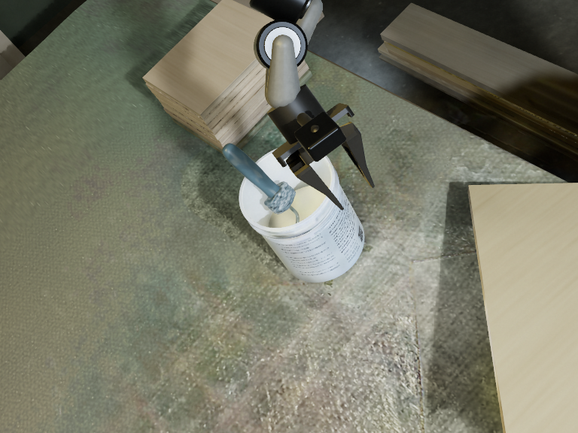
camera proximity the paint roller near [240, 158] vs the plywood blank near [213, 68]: the paint roller
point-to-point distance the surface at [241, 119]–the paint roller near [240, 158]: 1 ft
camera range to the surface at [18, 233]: 5 ft
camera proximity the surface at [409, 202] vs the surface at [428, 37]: the surface at [409, 202]
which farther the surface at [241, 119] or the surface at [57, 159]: the surface at [57, 159]
